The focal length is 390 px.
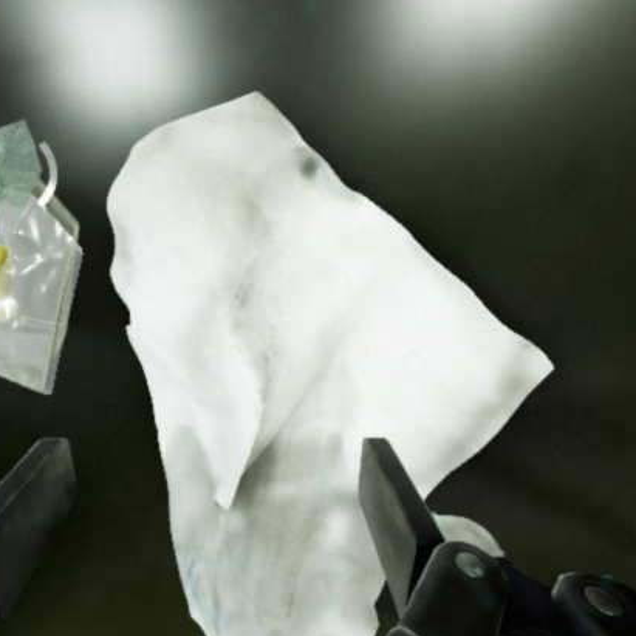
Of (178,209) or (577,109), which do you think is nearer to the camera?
(178,209)

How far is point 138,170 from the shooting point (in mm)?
95

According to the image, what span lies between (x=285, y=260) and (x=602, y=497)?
151 millimetres

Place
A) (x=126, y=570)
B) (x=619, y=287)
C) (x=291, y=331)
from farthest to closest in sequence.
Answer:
(x=126, y=570) > (x=619, y=287) > (x=291, y=331)

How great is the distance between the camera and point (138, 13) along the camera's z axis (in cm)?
12.1

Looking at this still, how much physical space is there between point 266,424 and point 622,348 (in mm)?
125

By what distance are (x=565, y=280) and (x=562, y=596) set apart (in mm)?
102

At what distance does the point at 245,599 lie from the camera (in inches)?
4.75

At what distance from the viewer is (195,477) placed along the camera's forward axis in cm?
13.6

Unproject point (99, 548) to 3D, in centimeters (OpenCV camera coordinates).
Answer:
(-11.8, 12.3, 18.7)

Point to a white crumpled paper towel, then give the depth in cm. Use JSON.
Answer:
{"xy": [268, 449], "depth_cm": 13.6}

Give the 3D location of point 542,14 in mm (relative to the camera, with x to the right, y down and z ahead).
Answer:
(61, -86, 124)

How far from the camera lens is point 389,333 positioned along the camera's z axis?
0.482ft

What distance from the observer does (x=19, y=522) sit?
78mm

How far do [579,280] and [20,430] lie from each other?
24.2cm

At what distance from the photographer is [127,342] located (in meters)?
0.154

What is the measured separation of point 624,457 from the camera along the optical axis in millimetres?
164

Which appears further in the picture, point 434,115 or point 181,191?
point 434,115
